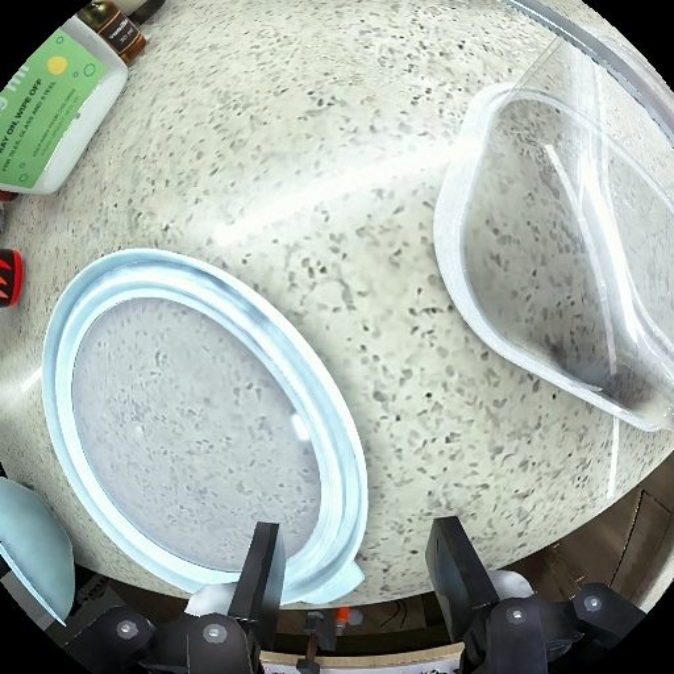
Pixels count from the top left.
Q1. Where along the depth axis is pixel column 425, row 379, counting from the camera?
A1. 9.7 cm

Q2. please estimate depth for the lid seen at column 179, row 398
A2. 10.3 cm

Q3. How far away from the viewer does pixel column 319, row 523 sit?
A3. 10.3 cm

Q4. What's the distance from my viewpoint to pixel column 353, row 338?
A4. 9.8 cm

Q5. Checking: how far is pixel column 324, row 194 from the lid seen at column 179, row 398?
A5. 9.7 cm

